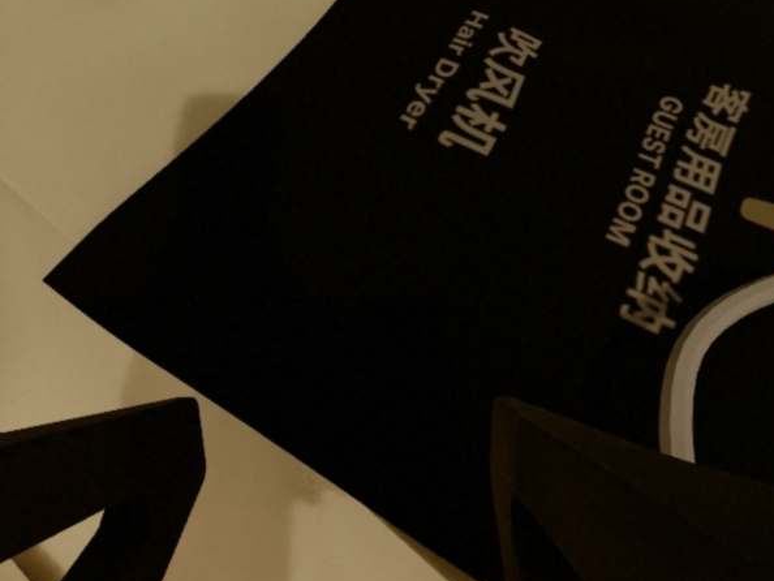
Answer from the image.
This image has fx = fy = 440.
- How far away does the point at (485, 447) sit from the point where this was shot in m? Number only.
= 0.106
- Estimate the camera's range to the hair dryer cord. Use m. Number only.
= 0.095
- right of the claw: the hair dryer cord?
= Yes
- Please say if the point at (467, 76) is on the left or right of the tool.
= right
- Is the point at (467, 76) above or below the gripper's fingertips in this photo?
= Above
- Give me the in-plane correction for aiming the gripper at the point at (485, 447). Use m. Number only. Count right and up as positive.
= +0.028, -0.024
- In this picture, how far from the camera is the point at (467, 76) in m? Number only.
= 0.158
